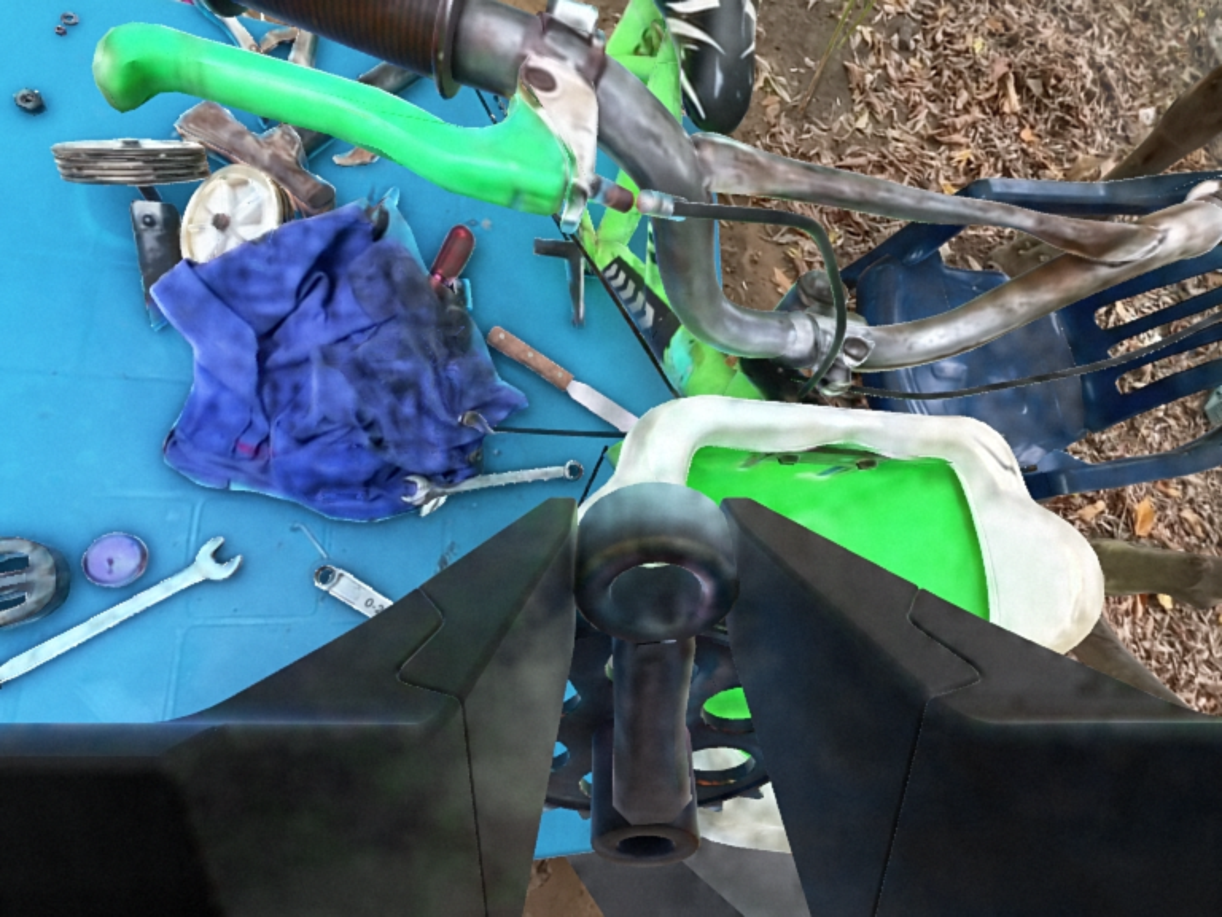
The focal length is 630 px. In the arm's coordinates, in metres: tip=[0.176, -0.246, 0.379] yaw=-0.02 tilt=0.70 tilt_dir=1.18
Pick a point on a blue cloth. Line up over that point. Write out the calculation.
Blue cloth: pixel (361, 382)
Spot straight below the gripper: (450, 605)
Offset right in the image: about -0.079 m
Offset up in the image: about 0.161 m
Image right, in the arm's axes = (cos(yaw), sin(yaw)) = (cos(-0.02), sin(-0.02)) = (1.000, -0.020)
Image up, in the arm's axes = (-sin(yaw), cos(yaw)) = (0.020, 1.000)
Move = offset right * image right + offset up * image up = -0.079 * (1.000, -0.020) + 0.161 * (0.020, 1.000) = (-0.076, 0.163) m
Target = tip + move = (0.176, -0.246) + (-0.076, 0.163) = (0.100, -0.083) m
Distance to move = sqrt((-0.076)^2 + 0.163^2) = 0.180 m
Lined up already (within 0.02 m)? 0.180 >= 0.02, so no
